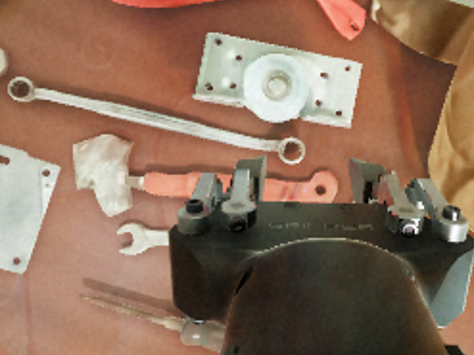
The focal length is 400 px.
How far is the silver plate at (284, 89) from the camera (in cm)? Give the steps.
True size: about 11.2 cm
Edges: (201, 68), (354, 100)
Apparent size = sqrt((354 - 201)^2 + (100 - 68)^2) = 156 px
Distance = focal length * true size / apparent size = 400 * 11.2 / 156 = 28.7 cm
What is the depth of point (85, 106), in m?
0.277
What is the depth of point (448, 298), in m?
0.114
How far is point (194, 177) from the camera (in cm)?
27.8
